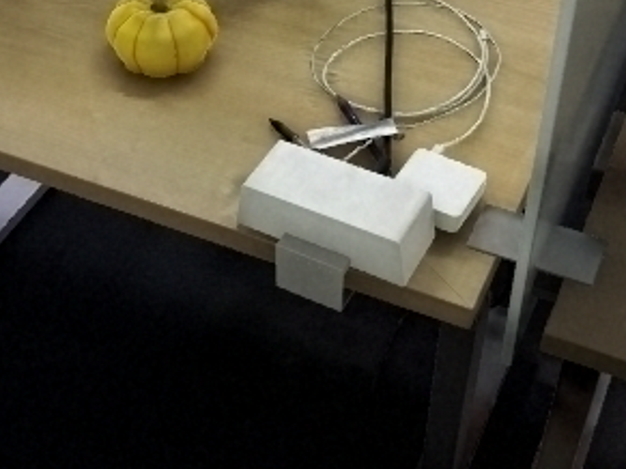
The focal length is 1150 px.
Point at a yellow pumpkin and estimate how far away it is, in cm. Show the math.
Position in the image: (145, 39)
Edges: (116, 5), (204, 55)
Size in pixels = sqrt((204 - 116)^2 + (55 - 5)^2) = 101 px
Physical size ≈ 12.1 cm
Depth = focal length * physical size / size in pixels = 1150 * 12.1 / 101 = 137.8 cm
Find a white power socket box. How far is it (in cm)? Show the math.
Position in the image: (332, 235)
Edges: (239, 200), (419, 263)
Size in pixels = sqrt((419 - 239)^2 + (263 - 200)^2) = 191 px
Physical size ≈ 18.8 cm
Depth = focal length * physical size / size in pixels = 1150 * 18.8 / 191 = 113.2 cm
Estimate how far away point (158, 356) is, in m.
2.087
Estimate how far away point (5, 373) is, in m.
2.066
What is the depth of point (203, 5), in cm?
136.1
